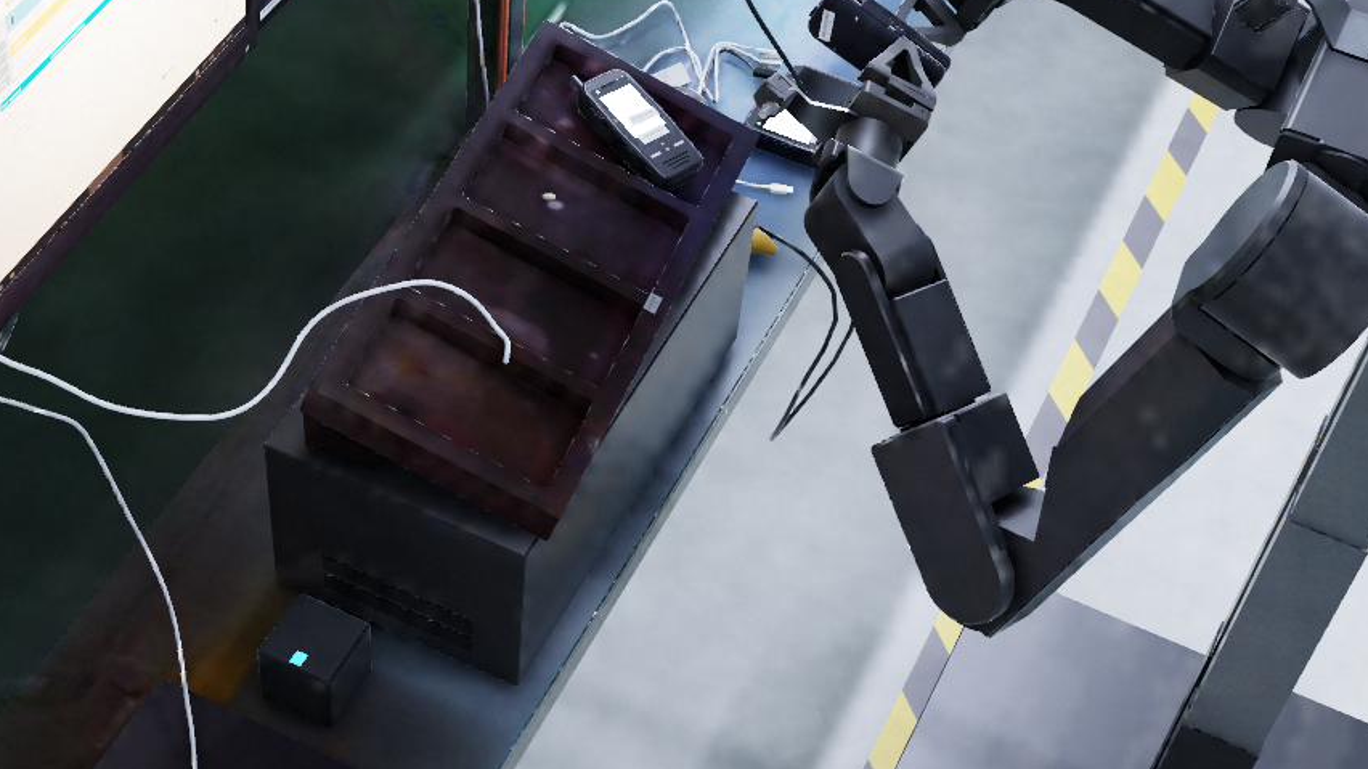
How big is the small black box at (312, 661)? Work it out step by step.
Real size ≈ 9.6 cm
Endpoints: (289, 709), (339, 610)
Size in pixels = √((339 - 289)² + (709 - 610)²) = 111 px
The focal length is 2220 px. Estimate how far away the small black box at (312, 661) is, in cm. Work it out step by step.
Distance from the camera = focal length × real size / size in pixels = 2220 × 9.6 / 111 = 192.0 cm
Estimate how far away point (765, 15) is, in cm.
248.9
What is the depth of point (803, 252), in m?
2.241
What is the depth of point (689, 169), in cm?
197.3
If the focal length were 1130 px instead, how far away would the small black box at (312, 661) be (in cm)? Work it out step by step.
Distance from the camera = focal length × real size / size in pixels = 1130 × 9.6 / 111 = 97.7 cm
